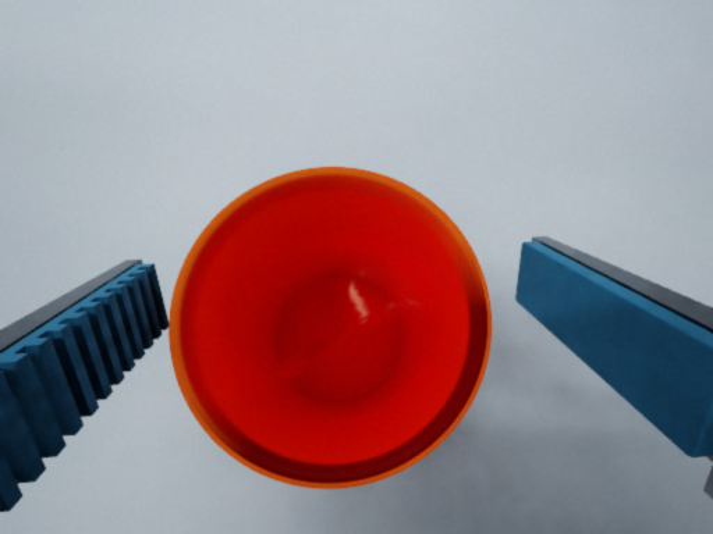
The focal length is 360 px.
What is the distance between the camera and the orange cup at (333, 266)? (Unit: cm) I'd say 14.2 centimeters.
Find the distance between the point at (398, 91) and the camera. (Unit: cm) The depth is 18.7 centimeters.
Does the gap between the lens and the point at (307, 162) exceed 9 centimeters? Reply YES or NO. YES
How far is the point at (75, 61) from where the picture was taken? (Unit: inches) I'd estimate 7.3 inches.
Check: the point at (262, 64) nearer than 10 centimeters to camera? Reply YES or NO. NO
